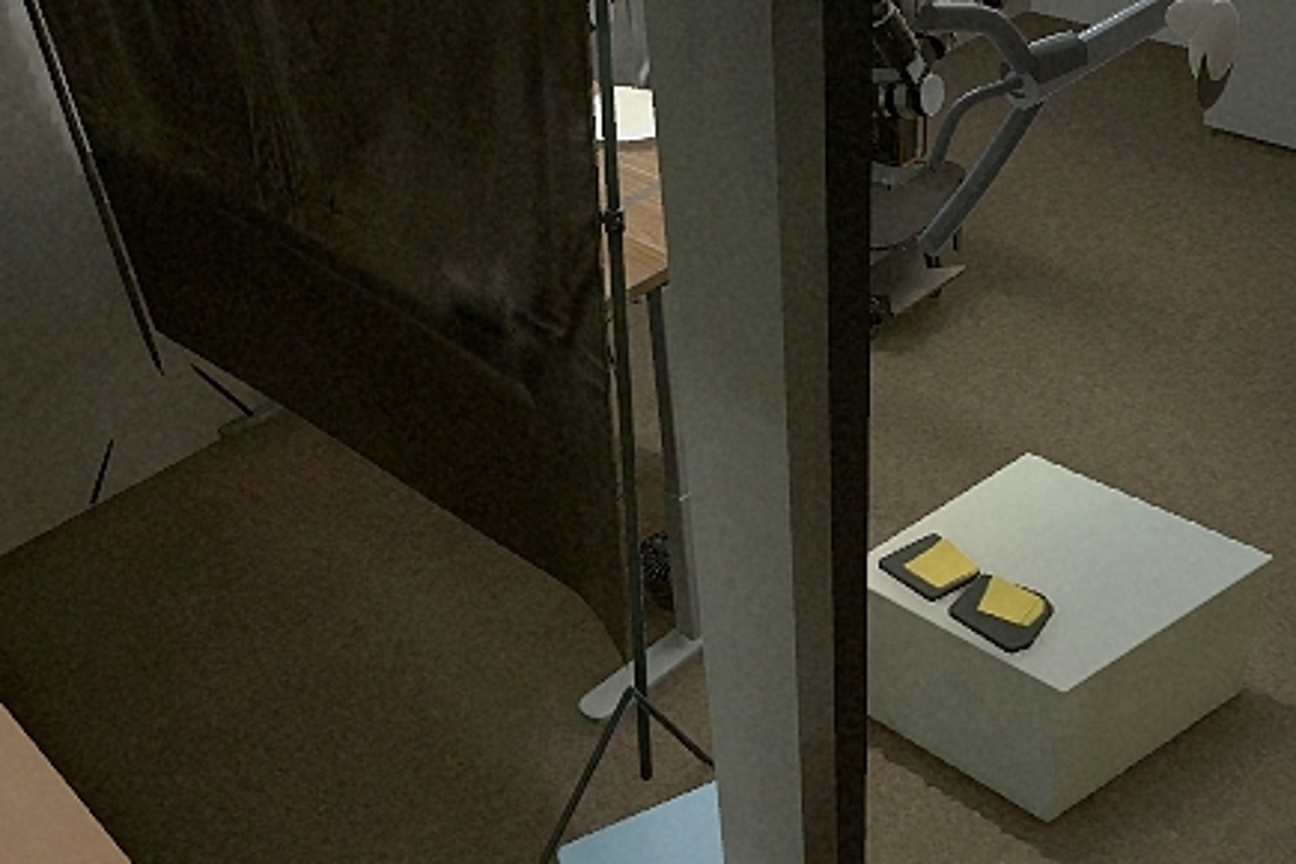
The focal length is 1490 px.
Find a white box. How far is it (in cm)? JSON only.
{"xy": [1166, 630], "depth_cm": 241.9}
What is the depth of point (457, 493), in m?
2.75
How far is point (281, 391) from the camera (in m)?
3.15
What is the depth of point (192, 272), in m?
3.17
